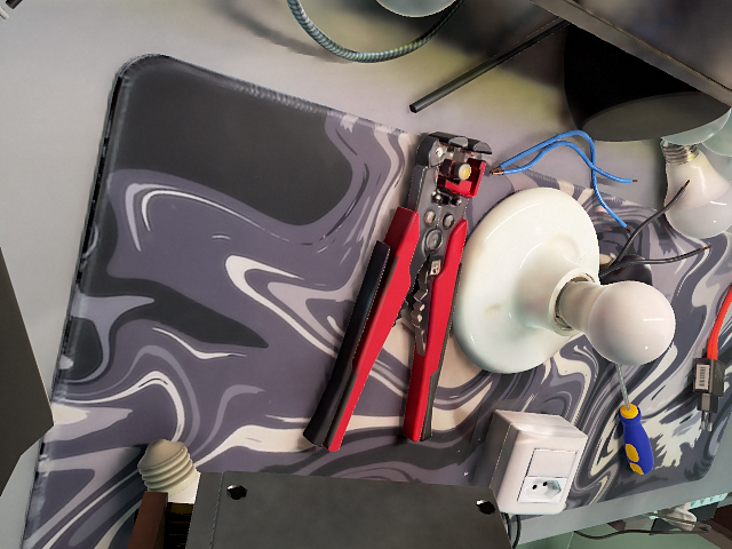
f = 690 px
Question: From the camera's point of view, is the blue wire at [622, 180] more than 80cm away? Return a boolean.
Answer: False

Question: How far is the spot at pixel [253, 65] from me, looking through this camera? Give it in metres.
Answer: 0.34

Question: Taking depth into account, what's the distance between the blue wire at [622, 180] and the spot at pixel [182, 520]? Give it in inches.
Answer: 18

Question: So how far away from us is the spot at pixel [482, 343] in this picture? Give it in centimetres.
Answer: 49

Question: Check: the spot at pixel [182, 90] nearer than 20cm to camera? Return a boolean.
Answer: False

